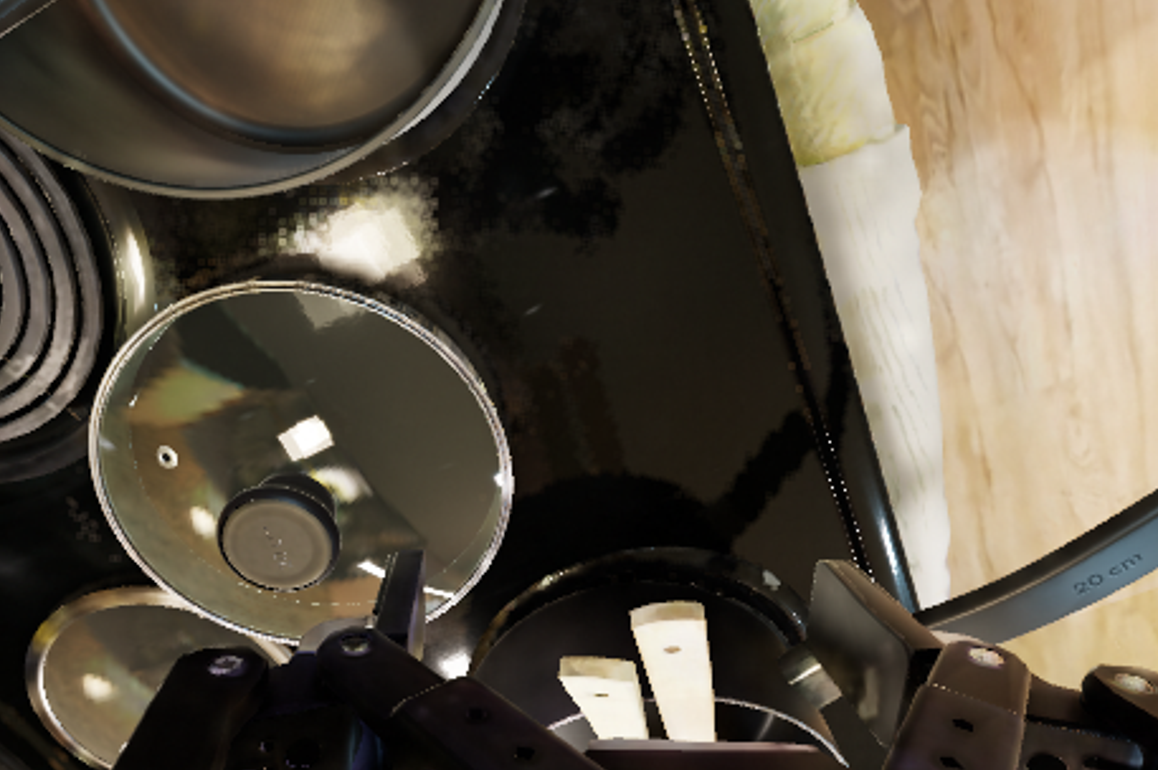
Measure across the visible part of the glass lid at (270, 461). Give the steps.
True size: about 20.2 cm
Endpoints: (96, 492), (498, 422)
Size in the image = sqrt((498 - 96)^2 + (492 - 422)^2) = 408 px
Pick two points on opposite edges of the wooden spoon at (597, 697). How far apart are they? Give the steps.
True size: about 2.6 cm
Endpoints: (572, 697), (641, 697)
Size in the image = 641 - 572 = 69 px
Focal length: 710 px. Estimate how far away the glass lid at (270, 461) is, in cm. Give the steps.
Depth = focal length * true size / size in the image = 710 * 20.2 / 408 = 35.2 cm
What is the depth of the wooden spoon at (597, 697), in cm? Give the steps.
Depth = focal length * true size / size in the image = 710 * 2.6 / 69 = 26.8 cm
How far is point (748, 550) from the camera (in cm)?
41.0
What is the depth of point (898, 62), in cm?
109.4
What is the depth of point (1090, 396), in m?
1.35
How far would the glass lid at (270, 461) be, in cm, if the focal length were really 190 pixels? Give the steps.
Depth = focal length * true size / size in the image = 190 * 20.2 / 408 = 9.4 cm
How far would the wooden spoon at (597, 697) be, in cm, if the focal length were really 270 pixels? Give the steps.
Depth = focal length * true size / size in the image = 270 * 2.6 / 69 = 10.2 cm
